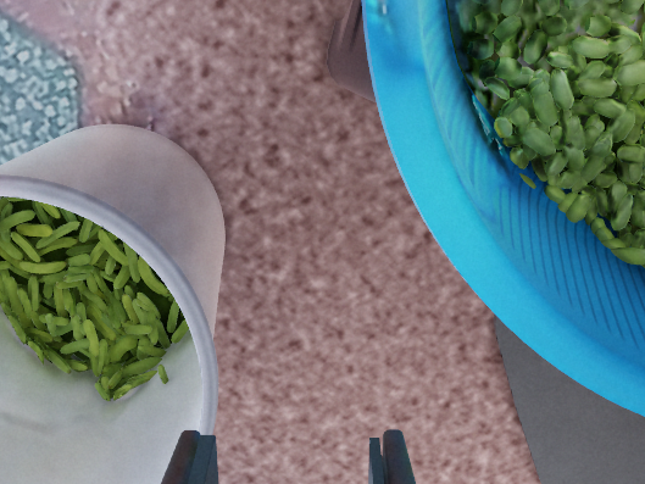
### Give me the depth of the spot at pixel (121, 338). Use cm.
91.3

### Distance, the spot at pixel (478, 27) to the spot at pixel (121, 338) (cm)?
63.5

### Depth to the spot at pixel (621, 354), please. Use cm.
34.9

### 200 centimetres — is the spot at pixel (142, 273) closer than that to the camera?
yes

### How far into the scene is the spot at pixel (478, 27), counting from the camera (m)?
0.396

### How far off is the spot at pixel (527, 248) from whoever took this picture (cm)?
36.7

